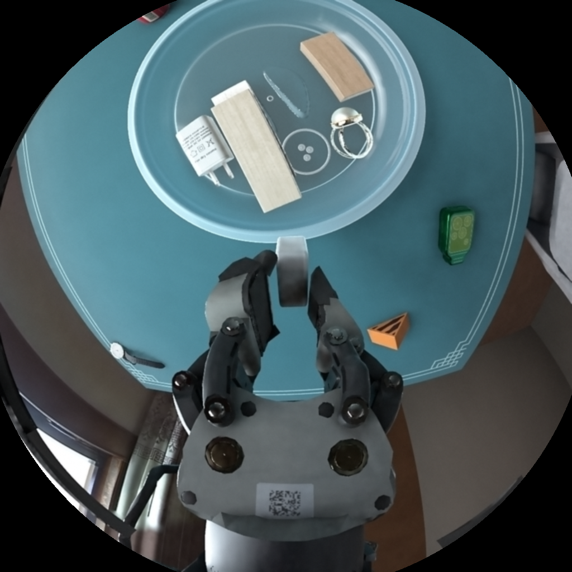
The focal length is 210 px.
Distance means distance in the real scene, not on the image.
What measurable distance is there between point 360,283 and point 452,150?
179 millimetres

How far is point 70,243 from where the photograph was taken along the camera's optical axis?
0.635ft

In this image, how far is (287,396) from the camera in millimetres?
378

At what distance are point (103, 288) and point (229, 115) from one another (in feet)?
0.99

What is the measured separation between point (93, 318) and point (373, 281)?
483mm

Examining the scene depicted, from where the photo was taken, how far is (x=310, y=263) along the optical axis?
210 millimetres

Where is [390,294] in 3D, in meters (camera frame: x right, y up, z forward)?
(0.124, -0.010, 0.228)

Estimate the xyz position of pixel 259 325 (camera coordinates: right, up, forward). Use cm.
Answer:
(-1.4, -2.0, 10.8)

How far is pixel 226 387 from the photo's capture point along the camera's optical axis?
0.06 metres

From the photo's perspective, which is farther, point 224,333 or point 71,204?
point 71,204

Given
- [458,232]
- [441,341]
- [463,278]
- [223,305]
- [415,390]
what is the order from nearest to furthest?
[223,305]
[458,232]
[463,278]
[441,341]
[415,390]

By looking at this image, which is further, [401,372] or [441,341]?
[401,372]

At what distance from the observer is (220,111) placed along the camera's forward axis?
0.10 metres

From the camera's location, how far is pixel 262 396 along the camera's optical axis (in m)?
0.38

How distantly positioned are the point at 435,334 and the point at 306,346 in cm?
21.1

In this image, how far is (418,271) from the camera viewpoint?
8.23 inches

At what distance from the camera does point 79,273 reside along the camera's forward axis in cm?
22.5

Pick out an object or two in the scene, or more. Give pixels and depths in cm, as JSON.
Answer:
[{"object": "orange triangle block", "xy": [391, 333], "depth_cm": 23.3}, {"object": "brown wooden block", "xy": [323, 57], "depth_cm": 8.6}, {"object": "wristwatch", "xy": [117, 352], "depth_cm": 31.7}, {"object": "pearl ring", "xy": [349, 115], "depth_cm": 10.8}, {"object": "green case", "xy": [454, 219], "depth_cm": 15.3}, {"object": "light wooden block", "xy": [266, 180], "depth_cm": 13.4}]
